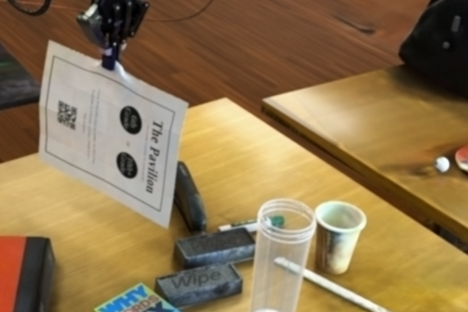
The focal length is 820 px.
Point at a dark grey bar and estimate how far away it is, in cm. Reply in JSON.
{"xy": [194, 286], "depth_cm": 122.0}
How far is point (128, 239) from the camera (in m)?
1.347
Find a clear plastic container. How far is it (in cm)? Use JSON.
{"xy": [272, 266], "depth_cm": 109.9}
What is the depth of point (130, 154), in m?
1.258
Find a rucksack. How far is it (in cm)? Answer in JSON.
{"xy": [453, 44], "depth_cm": 181.4}
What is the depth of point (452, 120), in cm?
176.9
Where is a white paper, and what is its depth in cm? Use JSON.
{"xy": [82, 114], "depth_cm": 128.8}
